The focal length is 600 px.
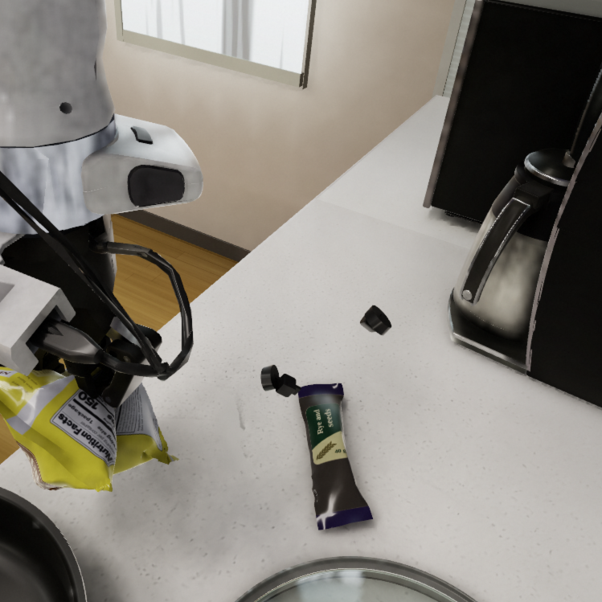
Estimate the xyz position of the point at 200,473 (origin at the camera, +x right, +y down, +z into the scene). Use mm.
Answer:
(-93, 160, 553)

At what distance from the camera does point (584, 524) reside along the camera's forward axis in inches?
21.96

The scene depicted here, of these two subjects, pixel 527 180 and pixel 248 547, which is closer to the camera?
pixel 248 547

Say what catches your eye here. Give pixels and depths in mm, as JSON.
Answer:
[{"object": "yellow chip bag", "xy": [38, 421], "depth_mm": 376}, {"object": "dark snack wrapper", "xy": [327, 468], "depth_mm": 556}]

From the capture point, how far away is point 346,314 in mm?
767

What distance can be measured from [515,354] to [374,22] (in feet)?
4.145

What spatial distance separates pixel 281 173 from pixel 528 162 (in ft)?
4.785

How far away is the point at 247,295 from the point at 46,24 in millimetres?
541

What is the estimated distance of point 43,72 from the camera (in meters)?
0.260

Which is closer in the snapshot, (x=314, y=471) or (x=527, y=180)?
(x=314, y=471)

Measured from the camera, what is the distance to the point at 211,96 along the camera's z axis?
2.041m

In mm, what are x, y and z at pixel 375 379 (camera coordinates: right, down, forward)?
(83, 88, 678)

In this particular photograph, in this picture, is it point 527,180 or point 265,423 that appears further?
point 527,180

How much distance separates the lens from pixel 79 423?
383mm

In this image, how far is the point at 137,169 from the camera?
310 mm

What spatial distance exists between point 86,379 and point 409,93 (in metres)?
1.554

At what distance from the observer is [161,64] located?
2.073 meters

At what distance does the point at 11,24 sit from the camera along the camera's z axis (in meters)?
0.241
